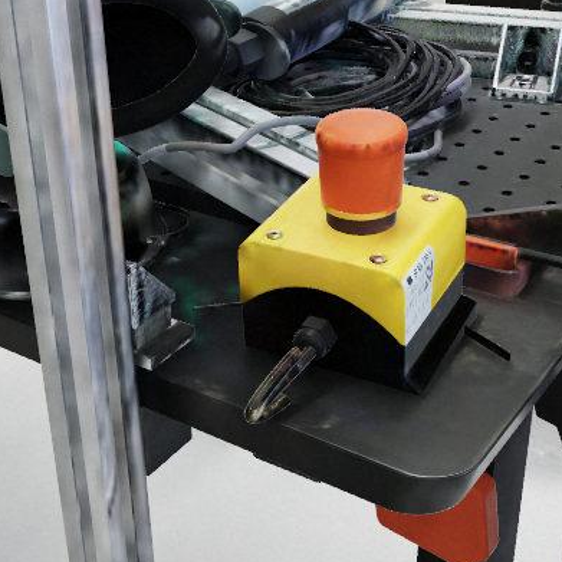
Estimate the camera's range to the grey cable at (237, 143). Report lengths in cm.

The grey cable at (237, 143) sits 55.6 centimeters from the camera.

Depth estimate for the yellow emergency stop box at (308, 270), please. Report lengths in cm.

As far as I can tell, the yellow emergency stop box at (308, 270) is 45.8 centimeters from the camera.

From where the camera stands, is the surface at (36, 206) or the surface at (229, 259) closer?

Weighing the surface at (36, 206) against the surface at (229, 259) for camera distance, the nearer is the surface at (36, 206).

